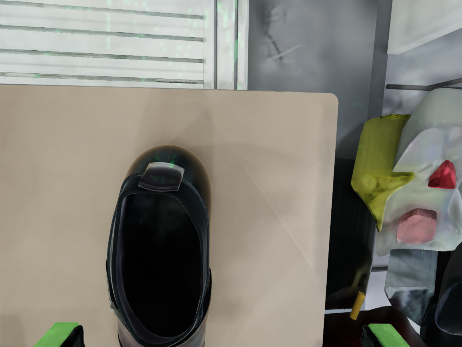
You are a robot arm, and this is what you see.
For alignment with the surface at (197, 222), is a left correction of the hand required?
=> yes
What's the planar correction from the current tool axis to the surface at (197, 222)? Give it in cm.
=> left by 2.0, up by 1.3
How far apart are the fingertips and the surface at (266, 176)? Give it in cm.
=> 17.7
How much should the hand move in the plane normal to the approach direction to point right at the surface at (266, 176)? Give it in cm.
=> right by 4.1, up by 2.8
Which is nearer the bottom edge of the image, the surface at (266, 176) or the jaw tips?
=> the jaw tips
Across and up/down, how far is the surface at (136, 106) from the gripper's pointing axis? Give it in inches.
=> left by 3.5, up by 3.9
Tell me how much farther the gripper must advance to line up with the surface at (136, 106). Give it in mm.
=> 152
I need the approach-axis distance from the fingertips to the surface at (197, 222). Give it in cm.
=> 7.0
